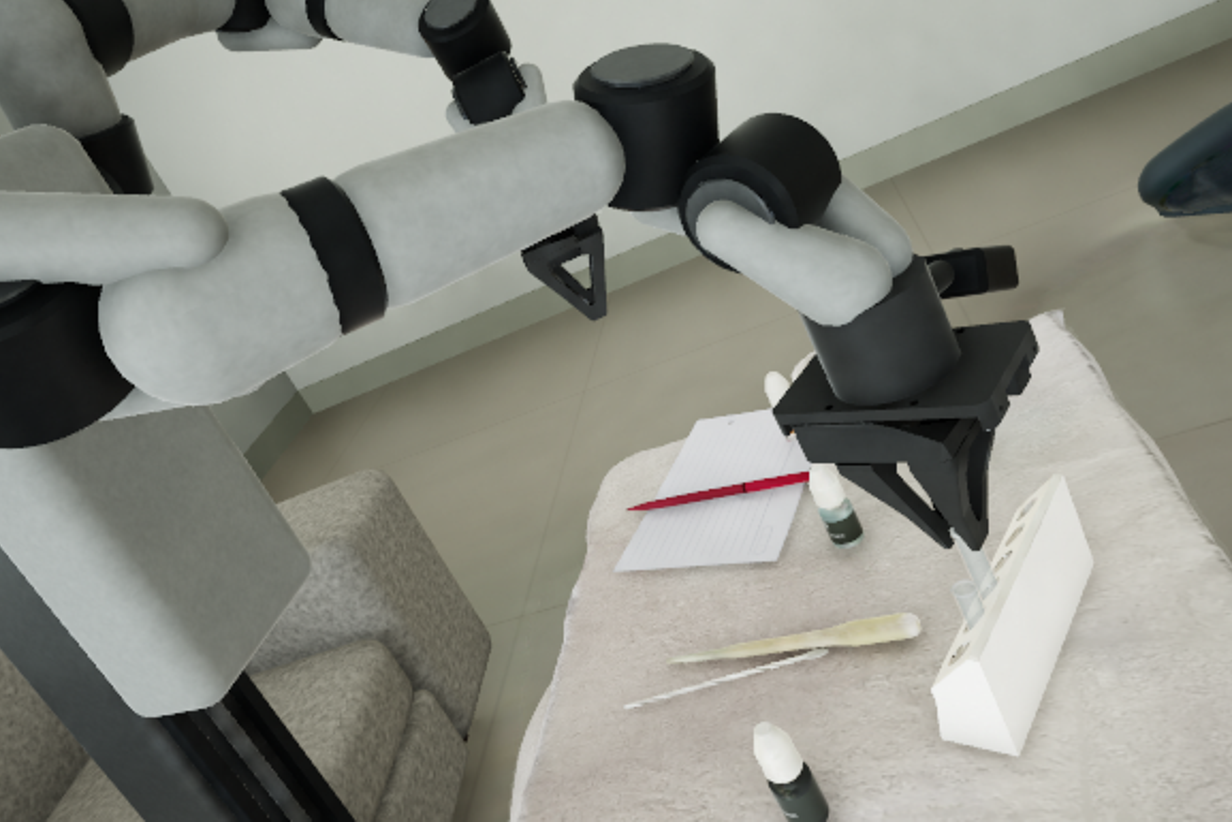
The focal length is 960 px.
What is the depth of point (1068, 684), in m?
0.469
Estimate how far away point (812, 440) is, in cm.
44.7
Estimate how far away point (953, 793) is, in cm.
44.8
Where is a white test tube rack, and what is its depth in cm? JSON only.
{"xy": [1015, 682], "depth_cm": 45.1}
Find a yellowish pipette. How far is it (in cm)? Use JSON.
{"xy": [882, 624], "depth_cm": 54.1}
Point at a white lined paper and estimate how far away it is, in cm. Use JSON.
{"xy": [765, 528], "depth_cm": 69.0}
